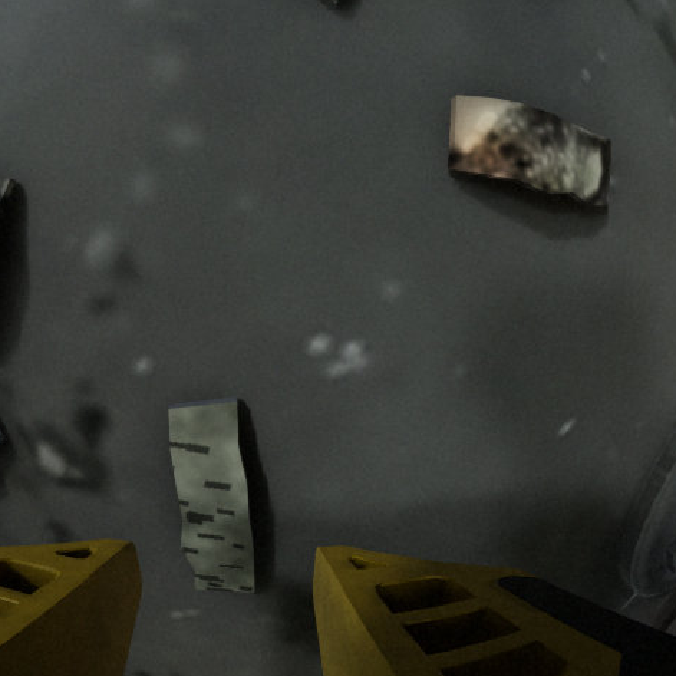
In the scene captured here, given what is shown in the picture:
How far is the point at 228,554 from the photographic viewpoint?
0.102m

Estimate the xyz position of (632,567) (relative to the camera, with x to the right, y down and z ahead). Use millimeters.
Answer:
(121, 96, 137)

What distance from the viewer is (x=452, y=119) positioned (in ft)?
0.302

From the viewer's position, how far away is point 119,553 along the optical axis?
0.207 ft

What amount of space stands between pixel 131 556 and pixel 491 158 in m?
0.110

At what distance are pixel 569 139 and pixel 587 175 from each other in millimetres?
11

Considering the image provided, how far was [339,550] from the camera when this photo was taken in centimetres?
7.2

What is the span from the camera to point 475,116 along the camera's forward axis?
89 millimetres

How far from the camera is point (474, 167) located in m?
0.092

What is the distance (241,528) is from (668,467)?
14.7 centimetres

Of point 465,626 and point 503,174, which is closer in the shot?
point 465,626

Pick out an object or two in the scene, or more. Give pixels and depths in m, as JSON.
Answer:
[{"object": "curled strip", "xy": [217, 551], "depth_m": 0.101}]

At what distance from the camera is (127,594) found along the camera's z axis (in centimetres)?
6.5

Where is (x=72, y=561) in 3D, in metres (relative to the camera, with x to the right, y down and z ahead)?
(-0.038, 0.036, 0.053)

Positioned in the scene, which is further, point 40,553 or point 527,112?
point 527,112

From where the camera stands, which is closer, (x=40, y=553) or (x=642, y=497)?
(x=40, y=553)

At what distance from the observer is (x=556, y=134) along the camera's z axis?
0.090 meters
